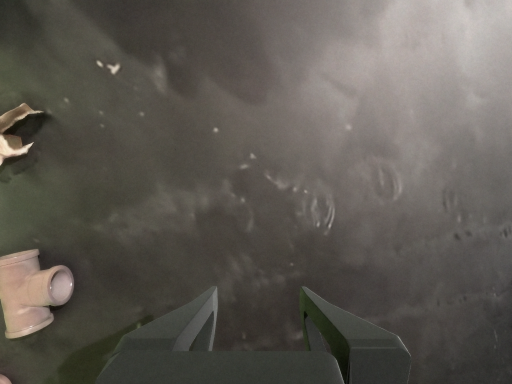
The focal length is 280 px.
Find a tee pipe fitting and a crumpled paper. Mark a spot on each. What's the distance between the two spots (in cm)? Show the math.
Tee pipe fitting: pixel (21, 294), depth ≈ 24.2 cm
Crumpled paper: pixel (11, 144), depth ≈ 25.5 cm
Offset across the image ≈ 13.2 cm
Depth offset = 25.5 - 24.2 = 1.3 cm
Distance = √(offset across the image² + depth offset²) = √(13.2² + 1.3²) = 13.3 cm
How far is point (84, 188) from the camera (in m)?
0.269
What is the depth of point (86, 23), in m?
0.259
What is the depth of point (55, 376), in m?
0.281
